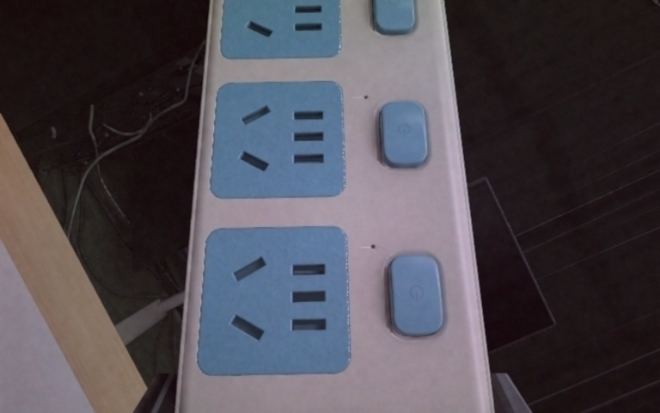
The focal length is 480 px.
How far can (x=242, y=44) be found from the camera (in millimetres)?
135

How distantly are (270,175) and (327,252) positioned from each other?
0.98 inches

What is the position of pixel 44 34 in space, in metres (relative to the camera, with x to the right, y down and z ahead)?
(-0.722, -0.433, 1.211)

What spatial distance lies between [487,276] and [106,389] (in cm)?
135.7

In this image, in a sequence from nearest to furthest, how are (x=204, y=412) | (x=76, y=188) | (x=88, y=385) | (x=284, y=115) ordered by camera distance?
1. (x=204, y=412)
2. (x=284, y=115)
3. (x=88, y=385)
4. (x=76, y=188)

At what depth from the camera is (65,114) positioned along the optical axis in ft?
4.04

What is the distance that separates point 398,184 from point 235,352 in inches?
2.18

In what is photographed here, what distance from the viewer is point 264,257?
0.11 metres

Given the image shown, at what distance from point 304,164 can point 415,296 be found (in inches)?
1.68

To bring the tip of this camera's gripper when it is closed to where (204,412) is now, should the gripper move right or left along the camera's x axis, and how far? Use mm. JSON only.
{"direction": "left", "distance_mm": 27}

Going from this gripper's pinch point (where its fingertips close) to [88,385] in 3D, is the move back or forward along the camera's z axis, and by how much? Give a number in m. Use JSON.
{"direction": "forward", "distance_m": 0.272}

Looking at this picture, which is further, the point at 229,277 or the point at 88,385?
the point at 88,385

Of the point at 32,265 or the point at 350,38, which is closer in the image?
the point at 350,38

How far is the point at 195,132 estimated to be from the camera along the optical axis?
1839 millimetres

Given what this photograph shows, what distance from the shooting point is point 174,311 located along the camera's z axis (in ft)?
5.80

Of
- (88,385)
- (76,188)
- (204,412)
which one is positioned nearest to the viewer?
(204,412)

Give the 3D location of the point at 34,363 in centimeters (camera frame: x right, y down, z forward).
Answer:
(-20.6, 11.0, 33.5)

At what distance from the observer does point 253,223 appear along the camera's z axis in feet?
0.38

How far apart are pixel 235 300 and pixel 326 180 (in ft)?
0.12

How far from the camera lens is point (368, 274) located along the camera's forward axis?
0.369 feet

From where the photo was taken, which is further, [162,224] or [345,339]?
[162,224]

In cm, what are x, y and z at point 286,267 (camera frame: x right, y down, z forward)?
(-1.0, 1.4, 11.3)

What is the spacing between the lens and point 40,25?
1.21 m

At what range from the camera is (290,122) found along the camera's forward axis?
12.6 centimetres

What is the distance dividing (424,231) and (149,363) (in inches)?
61.88

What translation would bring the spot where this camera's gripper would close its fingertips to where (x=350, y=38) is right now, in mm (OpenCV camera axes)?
(5, -94, 8)

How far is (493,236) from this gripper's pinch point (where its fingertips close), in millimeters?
1522
